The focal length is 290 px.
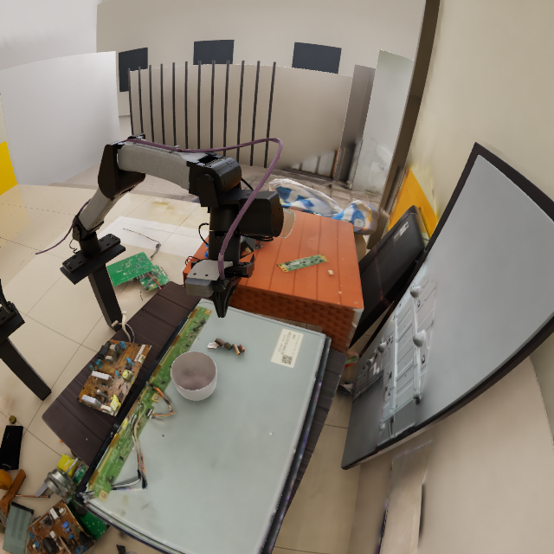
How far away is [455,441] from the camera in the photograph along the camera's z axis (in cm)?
37.0

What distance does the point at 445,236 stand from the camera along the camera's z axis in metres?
0.568

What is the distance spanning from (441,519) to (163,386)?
0.550m

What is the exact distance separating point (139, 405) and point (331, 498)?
581mm

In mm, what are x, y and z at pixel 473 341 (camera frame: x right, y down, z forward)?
(298, 98, 356)

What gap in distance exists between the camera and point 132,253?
4.347 ft

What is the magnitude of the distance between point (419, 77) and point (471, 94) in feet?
1.758

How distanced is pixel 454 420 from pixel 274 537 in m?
0.363

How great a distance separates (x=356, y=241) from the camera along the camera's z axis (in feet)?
4.047

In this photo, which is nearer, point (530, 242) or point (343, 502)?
point (530, 242)

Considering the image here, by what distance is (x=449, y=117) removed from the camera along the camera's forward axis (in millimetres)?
689

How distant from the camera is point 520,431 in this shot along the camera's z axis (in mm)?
243

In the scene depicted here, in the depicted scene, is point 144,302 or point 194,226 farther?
point 194,226

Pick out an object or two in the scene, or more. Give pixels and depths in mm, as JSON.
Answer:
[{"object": "black tablet", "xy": [7, 447], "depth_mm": 510}, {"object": "white round container", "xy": [196, 365], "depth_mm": 499}, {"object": "brown power board", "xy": [65, 517], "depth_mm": 413}, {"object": "green circuit board", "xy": [130, 264], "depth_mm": 1200}, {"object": "power supply board", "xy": [109, 384], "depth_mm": 441}]

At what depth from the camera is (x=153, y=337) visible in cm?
56.7

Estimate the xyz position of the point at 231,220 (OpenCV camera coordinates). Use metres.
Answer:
(-0.076, -0.095, 0.466)

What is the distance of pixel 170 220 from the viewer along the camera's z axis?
1584mm

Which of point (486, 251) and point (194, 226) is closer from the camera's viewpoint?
point (486, 251)
